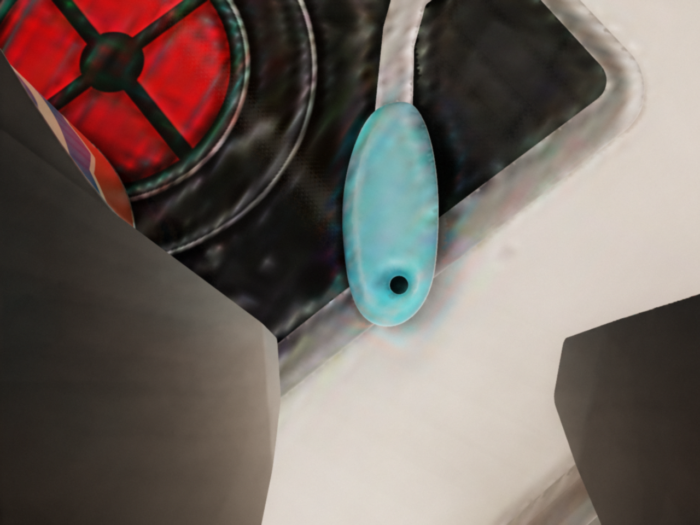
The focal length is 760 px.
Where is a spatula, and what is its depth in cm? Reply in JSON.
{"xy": [392, 140], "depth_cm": 15.5}
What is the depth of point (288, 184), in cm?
16.6
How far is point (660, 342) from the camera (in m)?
0.08
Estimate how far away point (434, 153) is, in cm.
16.6
